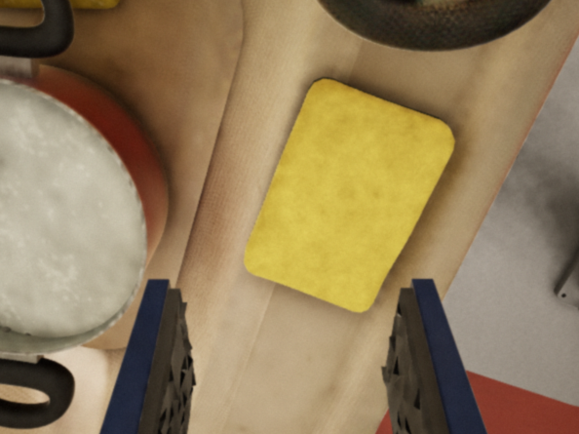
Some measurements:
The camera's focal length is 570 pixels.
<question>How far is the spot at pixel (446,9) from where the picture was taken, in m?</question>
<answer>0.166 m.</answer>
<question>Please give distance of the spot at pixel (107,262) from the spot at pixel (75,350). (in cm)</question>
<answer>Best guess: 14.7 cm.</answer>
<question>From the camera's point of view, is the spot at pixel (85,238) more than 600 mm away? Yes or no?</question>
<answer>no</answer>
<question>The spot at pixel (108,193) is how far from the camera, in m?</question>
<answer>Approximately 0.336 m.</answer>
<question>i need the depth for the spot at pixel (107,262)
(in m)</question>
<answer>The depth is 0.354 m.</answer>
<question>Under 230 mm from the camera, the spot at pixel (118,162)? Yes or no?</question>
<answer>no</answer>
